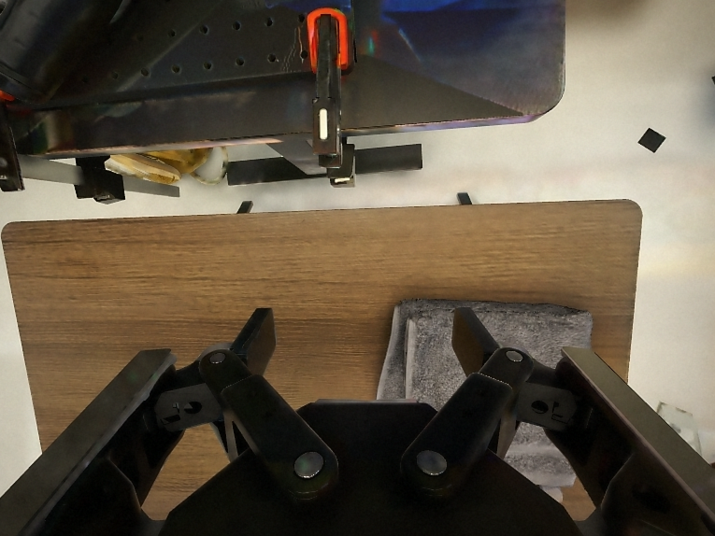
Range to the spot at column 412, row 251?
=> 310 mm
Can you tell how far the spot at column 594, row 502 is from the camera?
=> 85 mm
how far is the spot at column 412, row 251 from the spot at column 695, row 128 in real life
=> 1165 mm
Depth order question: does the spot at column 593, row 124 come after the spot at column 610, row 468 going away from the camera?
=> yep
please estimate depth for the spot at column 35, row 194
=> 1060 mm
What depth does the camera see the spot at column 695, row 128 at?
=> 923 mm
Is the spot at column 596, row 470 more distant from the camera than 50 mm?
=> yep
